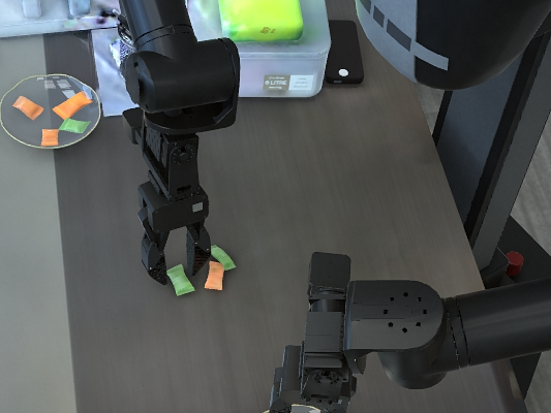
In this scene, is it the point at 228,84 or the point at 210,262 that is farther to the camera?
the point at 210,262

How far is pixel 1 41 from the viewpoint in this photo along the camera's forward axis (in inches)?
76.41

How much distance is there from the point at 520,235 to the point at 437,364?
1.205 m

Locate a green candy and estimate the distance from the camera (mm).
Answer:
(176, 277), 1669 mm

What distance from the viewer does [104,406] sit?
5.077 ft

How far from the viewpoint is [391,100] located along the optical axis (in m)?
1.934

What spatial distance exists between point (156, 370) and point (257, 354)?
140 mm

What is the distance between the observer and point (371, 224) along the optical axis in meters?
1.772

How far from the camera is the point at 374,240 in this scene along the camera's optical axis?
1755 millimetres

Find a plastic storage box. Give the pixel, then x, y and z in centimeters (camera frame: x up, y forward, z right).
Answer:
[296,81], at (20.0, 188.3, 3.3)

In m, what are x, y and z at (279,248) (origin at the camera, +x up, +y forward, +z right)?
(-0.061, 1.730, 0.006)

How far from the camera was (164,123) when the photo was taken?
1.448 metres

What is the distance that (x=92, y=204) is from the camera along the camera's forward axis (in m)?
1.750

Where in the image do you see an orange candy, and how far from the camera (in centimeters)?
(62, 108), 184.6 centimeters

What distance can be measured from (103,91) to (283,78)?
0.945ft

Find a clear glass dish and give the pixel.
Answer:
(46, 90)

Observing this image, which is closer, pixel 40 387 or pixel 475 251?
pixel 40 387

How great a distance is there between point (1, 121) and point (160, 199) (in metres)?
0.394

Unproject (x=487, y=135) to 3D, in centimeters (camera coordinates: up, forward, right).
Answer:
(11.1, 186.6, 33.3)

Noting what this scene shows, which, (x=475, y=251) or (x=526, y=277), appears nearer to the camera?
(x=475, y=251)

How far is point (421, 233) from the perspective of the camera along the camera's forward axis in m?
1.769
